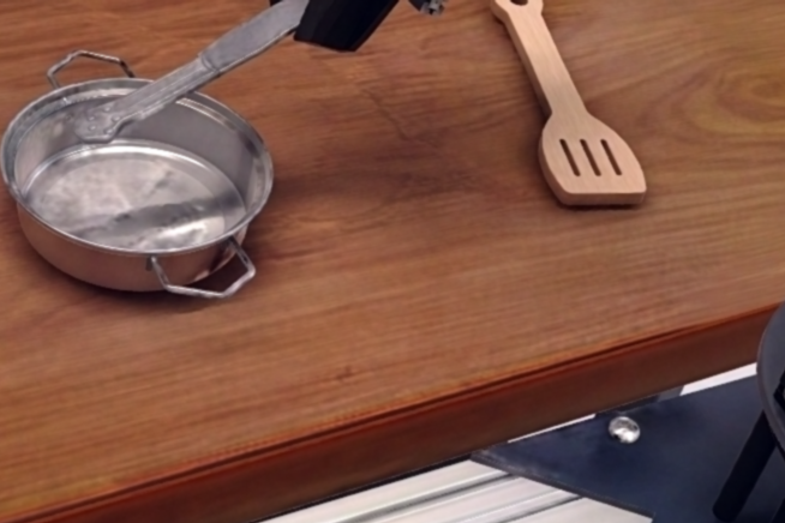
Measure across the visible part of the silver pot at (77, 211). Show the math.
Real size: about 10.0 cm
Edges: (6, 128), (245, 230)
Size in pixels = sqrt((245 - 6)^2 + (230 - 128)^2) = 260 px
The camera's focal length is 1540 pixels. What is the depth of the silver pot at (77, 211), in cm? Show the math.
Depth = focal length * real size / size in pixels = 1540 * 10.0 / 260 = 59.2 cm
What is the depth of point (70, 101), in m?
0.591
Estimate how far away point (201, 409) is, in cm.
52.7
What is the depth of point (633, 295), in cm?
61.4
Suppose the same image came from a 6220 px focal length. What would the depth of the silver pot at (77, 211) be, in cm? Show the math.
Depth = focal length * real size / size in pixels = 6220 * 10.0 / 260 = 239.2 cm
